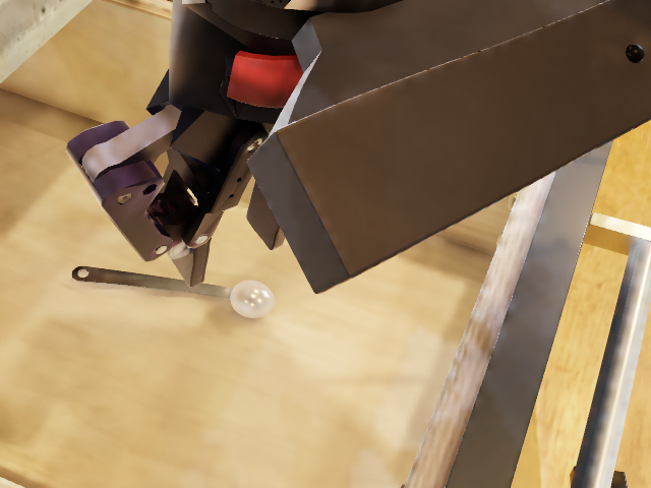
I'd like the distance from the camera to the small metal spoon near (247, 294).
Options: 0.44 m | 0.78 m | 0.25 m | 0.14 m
0.44 m
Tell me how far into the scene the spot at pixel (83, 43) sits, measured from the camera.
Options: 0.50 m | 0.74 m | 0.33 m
0.50 m
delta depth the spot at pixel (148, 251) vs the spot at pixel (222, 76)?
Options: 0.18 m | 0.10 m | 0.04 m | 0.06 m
0.06 m
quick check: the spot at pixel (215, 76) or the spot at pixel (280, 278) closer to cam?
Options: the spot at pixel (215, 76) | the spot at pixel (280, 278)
the spot at pixel (215, 76)
